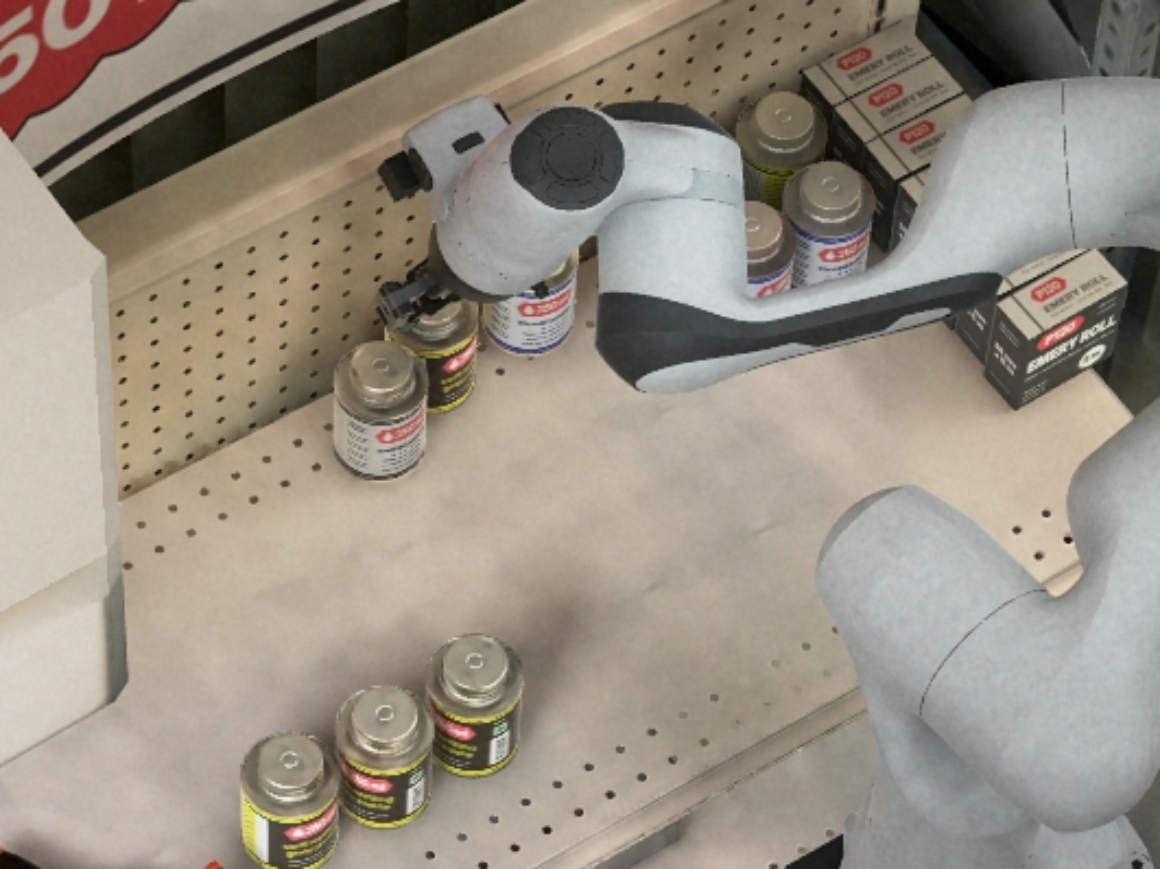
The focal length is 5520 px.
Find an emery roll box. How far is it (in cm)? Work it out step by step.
Pixel: (888, 108)
Edges: (825, 155), (941, 67)
Size in the image = √((941 − 825)² + (155 − 67)²) = 146 px
Physical size ≈ 10.4 cm
Depth = focal length × physical size ÷ size in the image = 5520 × 10.4 ÷ 146 = 393.2 cm
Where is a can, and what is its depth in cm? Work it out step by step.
Pixel: (374, 446)
Edges: (334, 410), (425, 413)
Size in the image = √((425 − 334)² + (413 − 410)²) = 91 px
Physical size ≈ 6.3 cm
Depth = focal length × physical size ÷ size in the image = 5520 × 6.3 ÷ 91 = 382.2 cm
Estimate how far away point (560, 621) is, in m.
3.785
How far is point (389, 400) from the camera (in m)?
3.780
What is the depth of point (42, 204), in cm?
297.5
